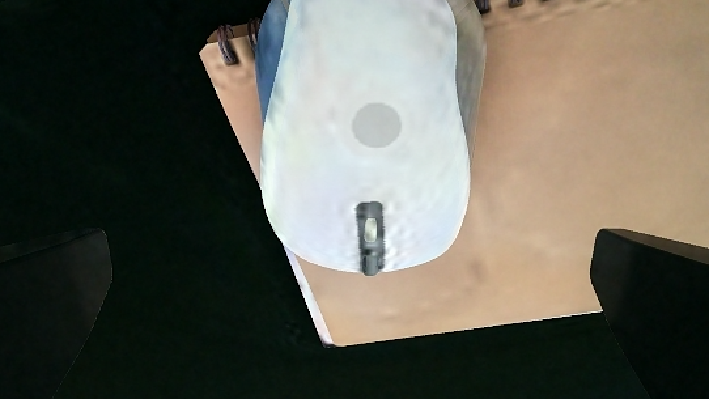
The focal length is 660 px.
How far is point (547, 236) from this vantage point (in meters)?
0.225

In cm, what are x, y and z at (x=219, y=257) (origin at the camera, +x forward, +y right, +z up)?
(24.2, -5.0, -2.1)

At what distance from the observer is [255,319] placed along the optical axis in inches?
10.65

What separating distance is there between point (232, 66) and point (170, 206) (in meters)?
0.068

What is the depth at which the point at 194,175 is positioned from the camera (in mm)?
214

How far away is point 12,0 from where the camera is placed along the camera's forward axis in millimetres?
171

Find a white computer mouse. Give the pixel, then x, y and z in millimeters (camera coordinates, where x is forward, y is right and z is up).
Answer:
(368,86), at (142, 3, 24)

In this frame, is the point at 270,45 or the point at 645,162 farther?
the point at 645,162

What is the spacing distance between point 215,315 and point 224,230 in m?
0.052

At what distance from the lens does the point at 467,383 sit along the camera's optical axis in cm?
30.9

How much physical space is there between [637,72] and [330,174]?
0.091 meters

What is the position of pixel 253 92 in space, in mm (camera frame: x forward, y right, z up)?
(181, -28, 30)

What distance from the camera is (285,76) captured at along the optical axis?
14.9 centimetres

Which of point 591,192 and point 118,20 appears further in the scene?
point 591,192

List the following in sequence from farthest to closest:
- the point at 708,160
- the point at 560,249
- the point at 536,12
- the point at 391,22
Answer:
the point at 560,249
the point at 708,160
the point at 536,12
the point at 391,22

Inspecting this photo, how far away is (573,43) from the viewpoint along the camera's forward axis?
0.172 meters

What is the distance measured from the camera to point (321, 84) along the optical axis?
0.144 metres

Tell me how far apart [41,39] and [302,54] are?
0.082m
